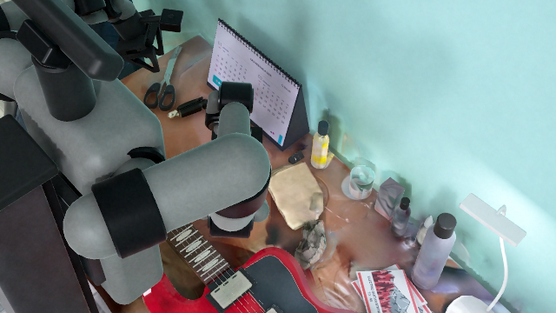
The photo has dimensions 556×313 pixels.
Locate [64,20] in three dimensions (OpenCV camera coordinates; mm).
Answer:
(-232, -148, 858)

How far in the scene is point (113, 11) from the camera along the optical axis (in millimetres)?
1469

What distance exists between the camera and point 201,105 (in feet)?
5.75

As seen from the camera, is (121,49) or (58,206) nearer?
(58,206)

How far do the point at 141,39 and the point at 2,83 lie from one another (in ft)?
1.73

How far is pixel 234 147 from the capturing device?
939mm

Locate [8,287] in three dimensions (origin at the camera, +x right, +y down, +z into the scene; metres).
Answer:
(-0.357, 0.173, 1.043)

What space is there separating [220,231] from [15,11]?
1.751ft

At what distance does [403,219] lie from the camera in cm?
153.0

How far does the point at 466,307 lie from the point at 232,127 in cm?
55.6

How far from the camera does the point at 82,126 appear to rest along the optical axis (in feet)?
3.13

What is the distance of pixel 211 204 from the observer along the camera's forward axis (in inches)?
36.92

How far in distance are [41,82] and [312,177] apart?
2.722ft

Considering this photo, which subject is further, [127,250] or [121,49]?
[121,49]

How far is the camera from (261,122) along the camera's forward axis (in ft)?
5.59

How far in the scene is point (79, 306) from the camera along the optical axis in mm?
1213

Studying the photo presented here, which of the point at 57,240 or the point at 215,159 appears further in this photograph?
the point at 57,240
